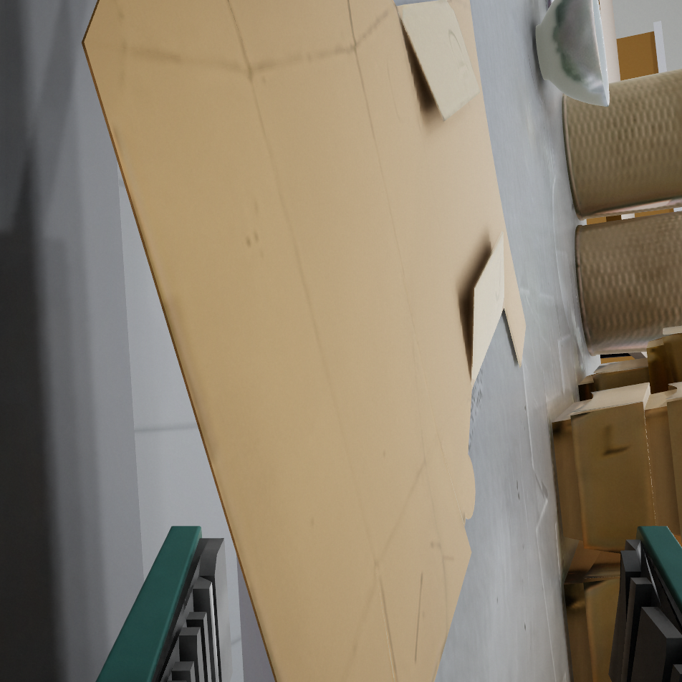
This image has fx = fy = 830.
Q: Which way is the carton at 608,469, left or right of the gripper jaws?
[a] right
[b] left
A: [a] right
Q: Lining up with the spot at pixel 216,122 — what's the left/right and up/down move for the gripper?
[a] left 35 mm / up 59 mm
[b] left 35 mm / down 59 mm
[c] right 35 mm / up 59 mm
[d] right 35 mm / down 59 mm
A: [a] left 35 mm / up 59 mm
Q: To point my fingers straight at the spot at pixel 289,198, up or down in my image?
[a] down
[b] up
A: [b] up
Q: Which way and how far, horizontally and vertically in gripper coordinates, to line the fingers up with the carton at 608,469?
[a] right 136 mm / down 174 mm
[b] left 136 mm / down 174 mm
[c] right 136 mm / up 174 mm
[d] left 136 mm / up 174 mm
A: [a] right 136 mm / down 174 mm
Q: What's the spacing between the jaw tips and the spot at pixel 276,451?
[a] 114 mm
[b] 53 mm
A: [b] 53 mm
